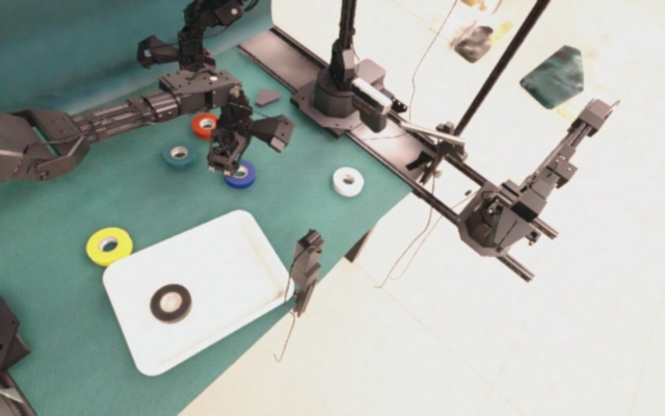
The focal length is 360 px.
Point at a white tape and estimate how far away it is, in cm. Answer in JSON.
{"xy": [356, 185], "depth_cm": 90.2}
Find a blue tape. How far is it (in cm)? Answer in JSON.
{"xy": [234, 184], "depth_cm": 84.0}
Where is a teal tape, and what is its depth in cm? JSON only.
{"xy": [167, 151], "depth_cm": 85.3}
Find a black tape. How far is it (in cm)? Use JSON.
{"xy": [162, 315], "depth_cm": 65.2}
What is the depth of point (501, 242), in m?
0.57
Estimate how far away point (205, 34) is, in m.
1.04
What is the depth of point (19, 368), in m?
0.59
